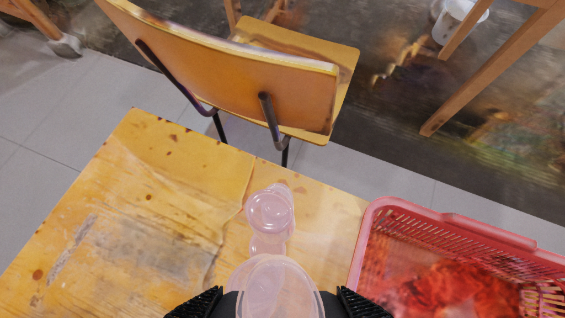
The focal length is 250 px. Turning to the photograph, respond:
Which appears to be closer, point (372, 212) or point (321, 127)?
point (372, 212)

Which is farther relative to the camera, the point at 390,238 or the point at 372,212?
the point at 390,238

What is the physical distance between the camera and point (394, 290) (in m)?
0.394

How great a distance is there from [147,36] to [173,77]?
0.141 meters

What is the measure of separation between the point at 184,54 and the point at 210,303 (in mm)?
333

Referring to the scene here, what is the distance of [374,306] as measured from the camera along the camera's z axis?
0.143 meters

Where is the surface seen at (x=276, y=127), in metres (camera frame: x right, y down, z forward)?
(-0.011, -0.061, 0.495)

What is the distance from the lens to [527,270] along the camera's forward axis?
0.352m

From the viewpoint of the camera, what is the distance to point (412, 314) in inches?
15.02

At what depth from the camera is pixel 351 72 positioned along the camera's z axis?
2.448ft

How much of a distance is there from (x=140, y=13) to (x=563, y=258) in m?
0.625

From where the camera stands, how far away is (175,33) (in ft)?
1.066

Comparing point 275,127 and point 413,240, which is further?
point 275,127

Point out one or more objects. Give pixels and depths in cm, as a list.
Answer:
- translucent cup [261, 205]: 27.4 cm
- wooden chair [294, 63]: 32.0 cm
- red plastic basket [390, 271]: 40.4 cm

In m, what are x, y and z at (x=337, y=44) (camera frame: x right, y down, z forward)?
(0.173, -0.361, 0.793)

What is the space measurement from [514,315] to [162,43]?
0.663m

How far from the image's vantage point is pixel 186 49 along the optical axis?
345 millimetres

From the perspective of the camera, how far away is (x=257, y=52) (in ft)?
1.033
